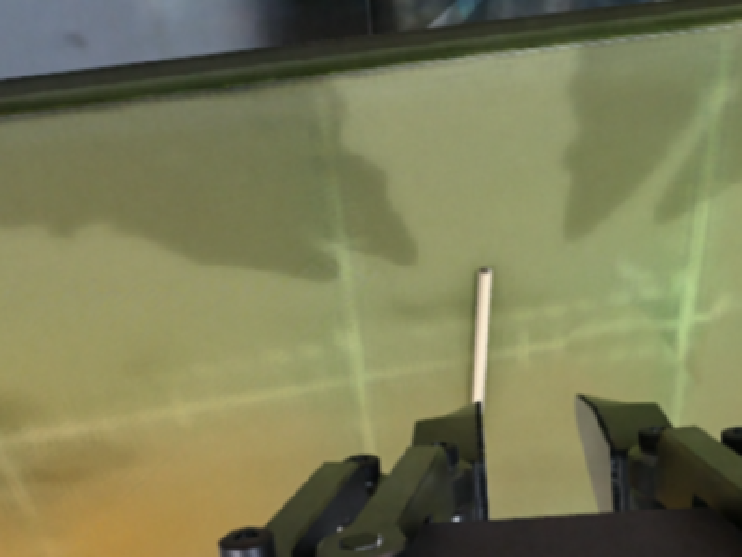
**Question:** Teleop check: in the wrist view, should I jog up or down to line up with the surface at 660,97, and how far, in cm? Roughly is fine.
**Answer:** up by 7

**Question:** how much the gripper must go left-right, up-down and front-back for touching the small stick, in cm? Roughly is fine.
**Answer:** left by 1, up by 1, forward by 5

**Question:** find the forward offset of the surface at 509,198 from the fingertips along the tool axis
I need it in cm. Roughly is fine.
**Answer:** 4

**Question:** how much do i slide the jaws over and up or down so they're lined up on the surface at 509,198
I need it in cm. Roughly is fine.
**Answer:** left by 0, up by 5

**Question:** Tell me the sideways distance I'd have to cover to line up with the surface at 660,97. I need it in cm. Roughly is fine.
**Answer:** right by 4

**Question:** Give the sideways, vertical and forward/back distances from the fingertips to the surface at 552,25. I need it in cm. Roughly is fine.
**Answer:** right by 1, up by 9, forward by 3

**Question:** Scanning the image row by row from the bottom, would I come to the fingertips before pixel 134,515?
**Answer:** no

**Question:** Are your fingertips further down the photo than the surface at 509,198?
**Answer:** yes

